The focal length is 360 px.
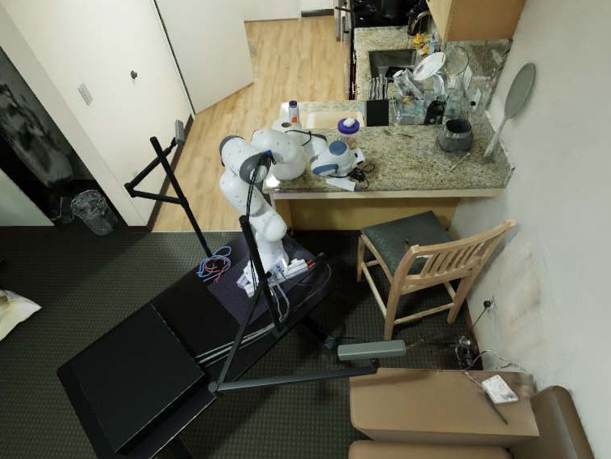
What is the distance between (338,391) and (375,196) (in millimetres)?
1156

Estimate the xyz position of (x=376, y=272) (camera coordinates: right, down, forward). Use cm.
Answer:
(51.1, 30.7, 261.2)

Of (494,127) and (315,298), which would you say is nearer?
(315,298)

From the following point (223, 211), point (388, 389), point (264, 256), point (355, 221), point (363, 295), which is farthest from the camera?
point (223, 211)

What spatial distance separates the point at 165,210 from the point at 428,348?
232.4cm

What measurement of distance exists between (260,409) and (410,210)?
1.607m

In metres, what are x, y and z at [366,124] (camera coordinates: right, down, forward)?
(0.363, -0.624, 2.169)

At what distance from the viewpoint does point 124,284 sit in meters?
2.694

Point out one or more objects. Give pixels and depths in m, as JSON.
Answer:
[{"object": "gray long-handled utensil", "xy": [527, 78], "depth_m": 1.553}, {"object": "wooden chair", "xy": [441, 258], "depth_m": 1.609}, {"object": "knife block", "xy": [375, 102], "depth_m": 2.125}]

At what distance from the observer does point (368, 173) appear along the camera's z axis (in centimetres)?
188.3

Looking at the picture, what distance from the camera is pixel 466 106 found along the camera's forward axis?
2.261 meters

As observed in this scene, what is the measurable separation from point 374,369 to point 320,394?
126.5cm

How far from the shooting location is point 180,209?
313.6 centimetres

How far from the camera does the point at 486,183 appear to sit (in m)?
1.786

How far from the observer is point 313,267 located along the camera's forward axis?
1.799m

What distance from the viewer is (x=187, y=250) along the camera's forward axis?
9.347 feet

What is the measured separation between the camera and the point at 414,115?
7.229 feet

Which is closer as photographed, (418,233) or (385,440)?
(385,440)
